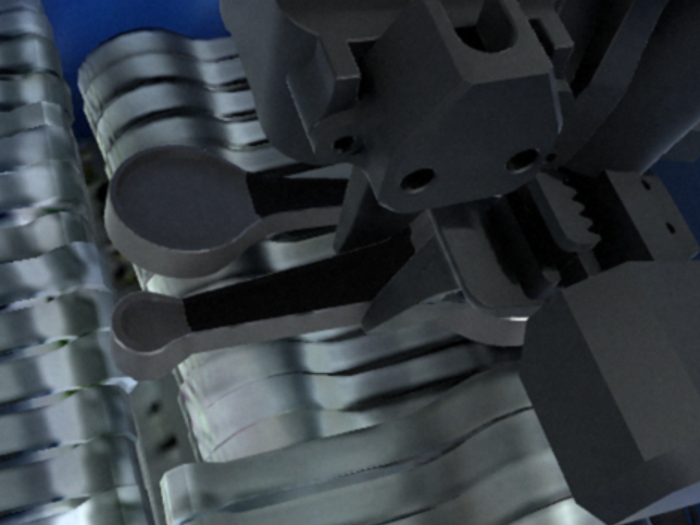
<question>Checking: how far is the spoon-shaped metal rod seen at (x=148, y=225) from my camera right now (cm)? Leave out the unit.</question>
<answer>34.7</answer>
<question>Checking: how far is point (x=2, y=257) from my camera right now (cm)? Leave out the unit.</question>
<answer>31.1</answer>
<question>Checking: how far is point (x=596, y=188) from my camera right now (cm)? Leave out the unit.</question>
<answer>19.2</answer>
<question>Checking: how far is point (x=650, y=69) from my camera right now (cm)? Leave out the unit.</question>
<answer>16.9</answer>
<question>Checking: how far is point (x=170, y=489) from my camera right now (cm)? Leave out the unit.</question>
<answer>29.2</answer>
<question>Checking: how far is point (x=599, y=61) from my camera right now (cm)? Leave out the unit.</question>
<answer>15.7</answer>
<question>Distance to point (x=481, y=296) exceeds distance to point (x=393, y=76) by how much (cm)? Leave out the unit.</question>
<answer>5.4</answer>
